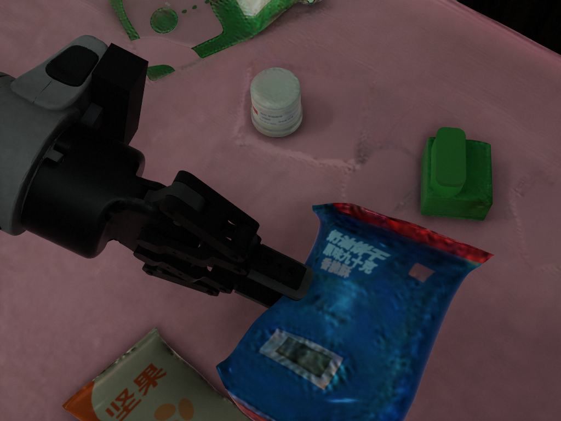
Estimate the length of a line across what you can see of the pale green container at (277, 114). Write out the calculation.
Actual size ~ 5.2 cm
Edges: (251, 117), (302, 113)
Size in pixels = sqrt((302 - 251)**2 + (117 - 113)**2) = 51 px
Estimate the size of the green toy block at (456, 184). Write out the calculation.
Actual size ~ 8.6 cm
Edges: (456, 218), (457, 128)
Size in pixels = sqrt((457 - 456)**2 + (218 - 128)**2) = 90 px
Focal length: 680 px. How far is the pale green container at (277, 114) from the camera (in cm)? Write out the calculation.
Distance = focal length * actual size / size in pixels = 680 * 5.2 / 51 = 69.3 cm
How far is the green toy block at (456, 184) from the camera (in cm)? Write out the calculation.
Distance = focal length * actual size / size in pixels = 680 * 8.6 / 90 = 65.0 cm
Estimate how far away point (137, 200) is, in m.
0.39
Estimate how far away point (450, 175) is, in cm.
60.3
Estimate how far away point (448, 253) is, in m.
0.45
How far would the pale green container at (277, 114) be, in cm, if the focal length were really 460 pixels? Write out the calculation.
Distance = focal length * actual size / size in pixels = 460 * 5.2 / 51 = 46.9 cm
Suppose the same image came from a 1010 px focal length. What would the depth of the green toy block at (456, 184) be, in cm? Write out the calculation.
Distance = focal length * actual size / size in pixels = 1010 * 8.6 / 90 = 96.5 cm
